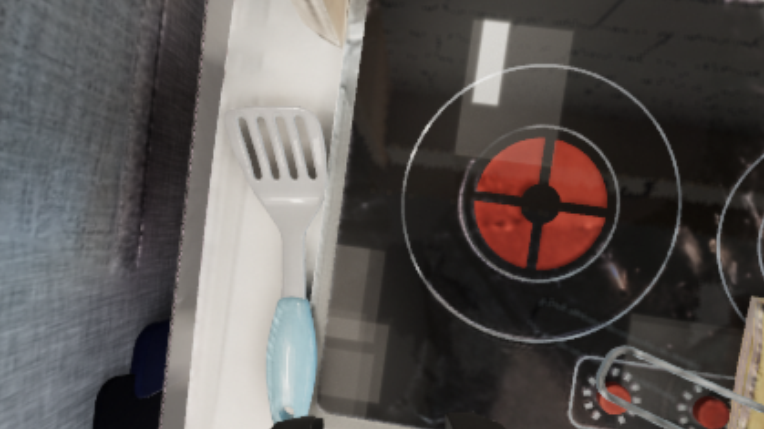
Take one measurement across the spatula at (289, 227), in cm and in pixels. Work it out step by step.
Physical size ≈ 10.7 cm
Edges: (270, 106), (314, 383)
Size in the image = √((314 − 270)² + (383 − 106)²) = 280 px
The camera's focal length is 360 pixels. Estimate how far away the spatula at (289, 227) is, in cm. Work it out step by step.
Distance from the camera = focal length × physical size ÷ size in the image = 360 × 10.7 ÷ 280 = 13.8 cm
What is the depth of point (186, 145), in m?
0.261
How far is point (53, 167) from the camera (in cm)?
16.6
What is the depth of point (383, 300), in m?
0.146
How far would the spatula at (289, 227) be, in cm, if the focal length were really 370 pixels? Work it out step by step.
Distance from the camera = focal length × physical size ÷ size in the image = 370 × 10.7 ÷ 280 = 14.1 cm
